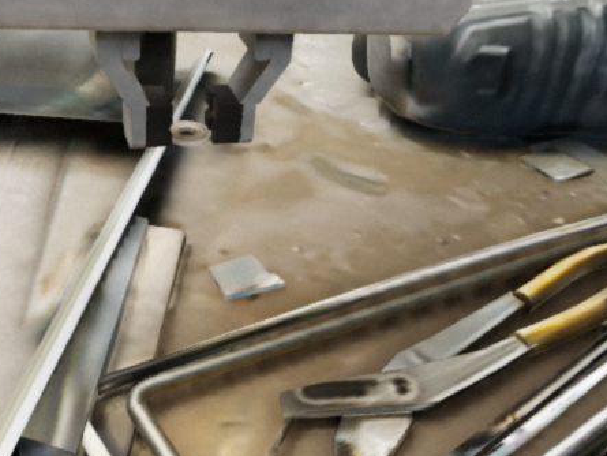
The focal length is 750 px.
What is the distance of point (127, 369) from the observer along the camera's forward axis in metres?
0.272

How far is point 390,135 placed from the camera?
0.448 metres

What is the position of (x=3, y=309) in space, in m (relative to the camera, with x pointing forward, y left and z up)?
(0.311, 0.122, -0.033)

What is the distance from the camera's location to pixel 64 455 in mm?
242

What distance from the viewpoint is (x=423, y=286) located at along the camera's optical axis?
13.39 inches

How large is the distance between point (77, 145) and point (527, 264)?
24.4 centimetres

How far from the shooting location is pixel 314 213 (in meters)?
0.379

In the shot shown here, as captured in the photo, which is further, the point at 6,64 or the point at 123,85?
the point at 6,64

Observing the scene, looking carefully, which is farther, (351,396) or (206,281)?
(206,281)

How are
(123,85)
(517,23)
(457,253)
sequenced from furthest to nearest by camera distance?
(517,23) > (457,253) > (123,85)

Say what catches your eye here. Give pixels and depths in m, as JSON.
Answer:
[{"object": "yellow handled pliers", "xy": [385, 418], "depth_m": 0.269}, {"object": "grey housing", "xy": [600, 10], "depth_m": 0.408}, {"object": "metal washer", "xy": [178, 127], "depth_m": 0.289}]

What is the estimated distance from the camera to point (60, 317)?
294 mm

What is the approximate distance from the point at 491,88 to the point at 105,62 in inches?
9.42

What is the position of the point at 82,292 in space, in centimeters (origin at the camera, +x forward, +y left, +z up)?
(29.6, 8.6, -2.5)

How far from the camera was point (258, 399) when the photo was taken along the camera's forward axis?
0.281 m

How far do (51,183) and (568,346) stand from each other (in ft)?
0.851

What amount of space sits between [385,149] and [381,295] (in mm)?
127

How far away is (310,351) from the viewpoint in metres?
0.303
